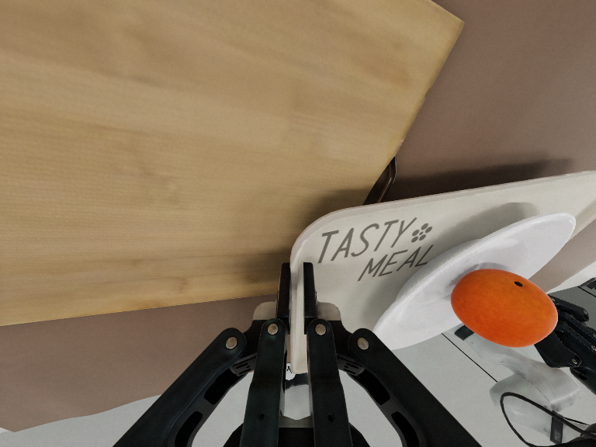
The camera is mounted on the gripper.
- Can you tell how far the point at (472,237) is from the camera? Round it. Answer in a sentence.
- Measured from the camera, the point at (472,237) is 0.19 m away.
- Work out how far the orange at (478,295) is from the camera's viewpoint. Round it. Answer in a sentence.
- The orange at (478,295) has a depth from the camera of 0.20 m.
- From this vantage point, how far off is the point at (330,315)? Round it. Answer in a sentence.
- The point at (330,315) has a depth from the camera of 0.10 m.
